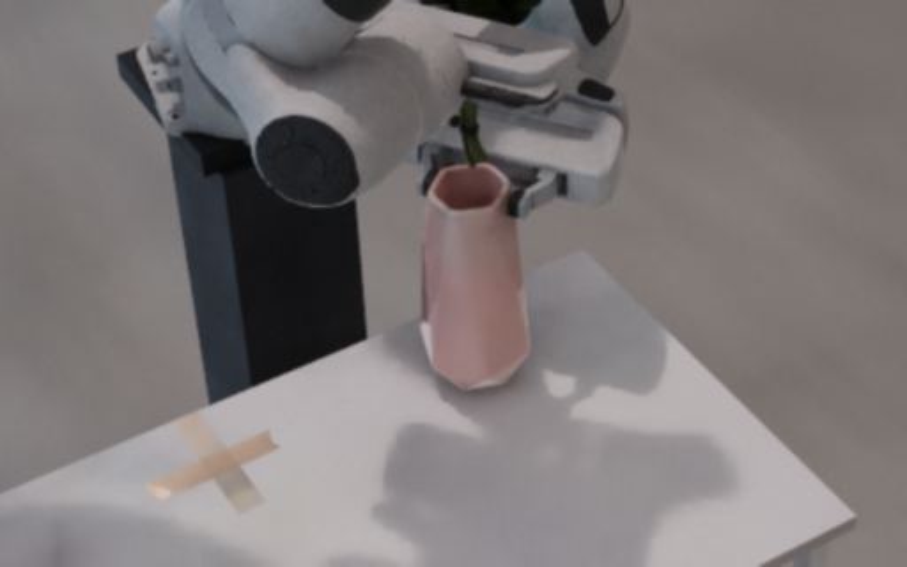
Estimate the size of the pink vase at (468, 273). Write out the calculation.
Physical size ≈ 19.8 cm
Edge pixels: (458, 164), (480, 388)
Apparent size = √((480 - 458)² + (388 - 164)²) = 225 px
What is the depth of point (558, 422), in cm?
168.5
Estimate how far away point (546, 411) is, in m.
1.695
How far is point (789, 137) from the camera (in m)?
3.208
